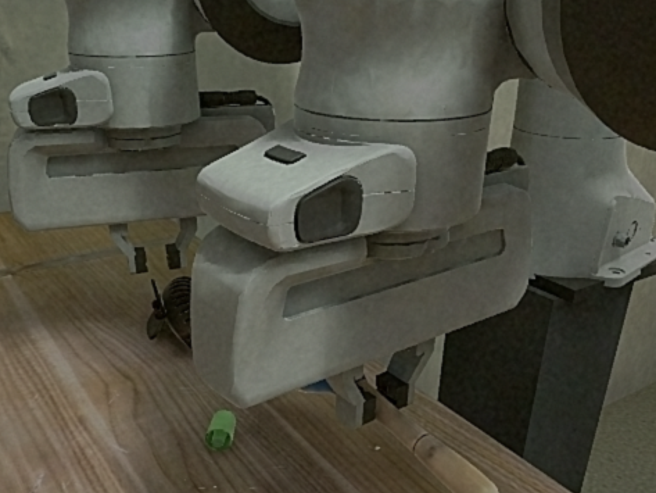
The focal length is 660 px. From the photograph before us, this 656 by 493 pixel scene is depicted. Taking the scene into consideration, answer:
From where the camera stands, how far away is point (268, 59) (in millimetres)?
422

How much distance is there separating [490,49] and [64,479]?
1.089 feet

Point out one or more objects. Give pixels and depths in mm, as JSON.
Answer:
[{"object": "colourful maraca", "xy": [405, 431], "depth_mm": 341}]

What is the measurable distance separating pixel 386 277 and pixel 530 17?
4.95 inches

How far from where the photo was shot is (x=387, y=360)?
4.613 feet

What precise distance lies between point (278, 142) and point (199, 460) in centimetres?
21.9

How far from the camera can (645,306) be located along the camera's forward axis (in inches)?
77.56

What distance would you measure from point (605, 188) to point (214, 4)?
43.8 cm

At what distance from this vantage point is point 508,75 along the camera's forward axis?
0.290m

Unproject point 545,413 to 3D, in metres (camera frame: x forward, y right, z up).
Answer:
(0.722, 0.242, -0.189)

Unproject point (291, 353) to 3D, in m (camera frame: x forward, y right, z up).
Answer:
(0.293, -0.016, -0.049)

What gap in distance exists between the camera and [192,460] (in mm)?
406

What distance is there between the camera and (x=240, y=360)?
273 mm

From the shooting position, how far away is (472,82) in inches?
10.96

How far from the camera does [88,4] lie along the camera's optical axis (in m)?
0.450
